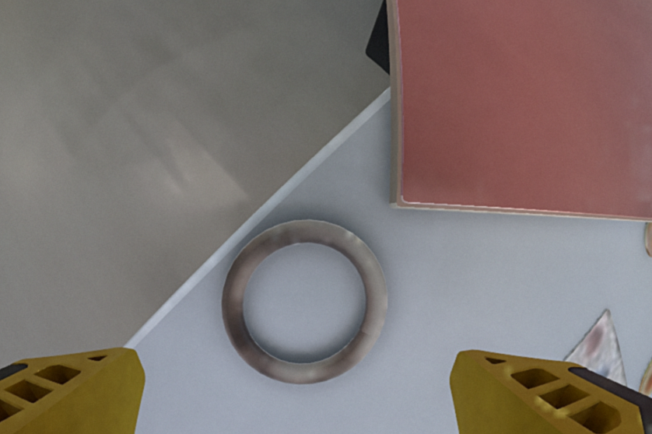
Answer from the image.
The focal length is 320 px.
1. Is the gap between the fingertips and the brown ring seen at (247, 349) smaller than 3 centimetres? True or false?
False
2. Work out how far the gripper fingertips are from the amber-brown oval disc seen at (650, 234). Report lengths in cm. Answer in a sentence.
From the end effector fingertips to the amber-brown oval disc seen at (650, 234) it is 25.6 centimetres.
3. which direction should the robot hand go, and how much, to face the spot at pixel (579, 120) straight on
Report lengths in cm. Answer in a sentence.
Pointing the fingers straight at the spot at pixel (579, 120) calls for a shift of 15.1 centimetres to the right and 7.6 centimetres up.
4. How far does the spot at pixel (459, 97) lie from the point of view of this shot, in cm? Answer in a sentence.
The spot at pixel (459, 97) lies at roughly 12.5 centimetres from the camera.
5. how far do I still have to push forward to be even with the spot at pixel (587, 31)
Report lengths in cm. Answer in a sentence.
Counting only the direction the gripper points, the spot at pixel (587, 31) is ahead of the jaw tips by 9.4 centimetres.
